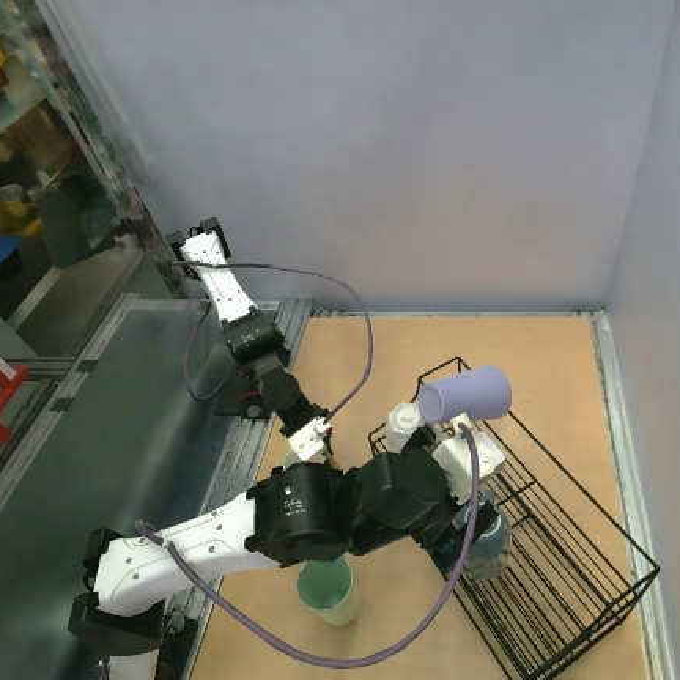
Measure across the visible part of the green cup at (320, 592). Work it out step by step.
Real size ~ 8.7 cm
Edge pixels: (299, 596), (355, 588)
Size in pixels = sqrt((355 - 299)**2 + (596 - 588)**2) = 57 px
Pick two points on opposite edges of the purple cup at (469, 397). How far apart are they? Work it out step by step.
Real size ~ 14.6 cm
Edge pixels: (418, 410), (509, 387)
Size in pixels = sqrt((509 - 418)**2 + (410 - 387)**2) = 94 px
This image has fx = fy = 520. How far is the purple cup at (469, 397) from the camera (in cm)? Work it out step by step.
Distance from the camera = focal length * real size / size in pixels = 520 * 14.6 / 94 = 80.8 cm
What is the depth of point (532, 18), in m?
0.892
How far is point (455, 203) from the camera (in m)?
1.158
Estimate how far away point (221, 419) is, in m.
1.187
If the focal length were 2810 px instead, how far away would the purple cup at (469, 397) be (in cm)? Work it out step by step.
Distance from the camera = focal length * real size / size in pixels = 2810 * 14.6 / 94 = 436.4 cm
